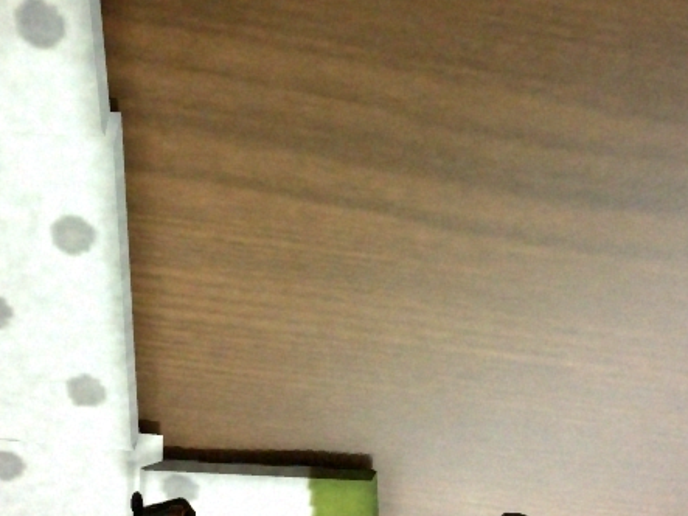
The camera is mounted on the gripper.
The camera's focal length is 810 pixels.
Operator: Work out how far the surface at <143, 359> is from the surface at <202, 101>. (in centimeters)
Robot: They're about 5.8 cm apart.
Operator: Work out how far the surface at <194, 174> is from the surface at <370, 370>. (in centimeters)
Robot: They're about 5.5 cm apart.
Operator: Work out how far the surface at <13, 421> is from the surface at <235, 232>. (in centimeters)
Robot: They're about 6.5 cm apart.
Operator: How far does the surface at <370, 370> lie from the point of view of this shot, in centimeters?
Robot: I'd say 17.3 cm.
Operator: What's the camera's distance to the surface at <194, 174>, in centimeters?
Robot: Maybe 15.5 cm.
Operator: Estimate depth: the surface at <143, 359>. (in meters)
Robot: Its depth is about 0.173 m.
